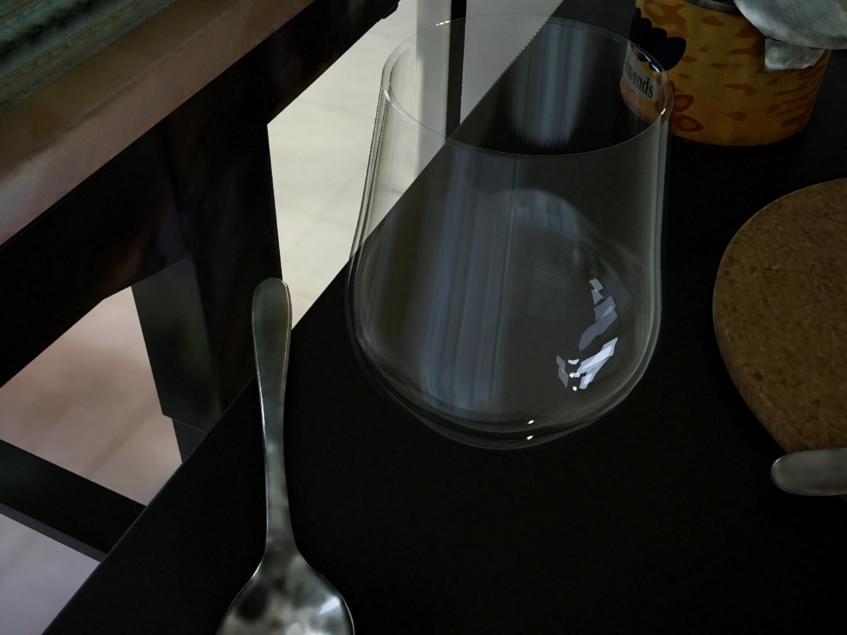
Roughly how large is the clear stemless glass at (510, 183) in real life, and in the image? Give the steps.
Real span ≈ 11.6 cm
Endpoints: (499, 453), (517, 13)
Apparent span = √((517 - 499)² + (453 - 13)²) = 440 px
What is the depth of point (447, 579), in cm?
25.0
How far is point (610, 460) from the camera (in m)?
0.280
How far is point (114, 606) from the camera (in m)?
0.242
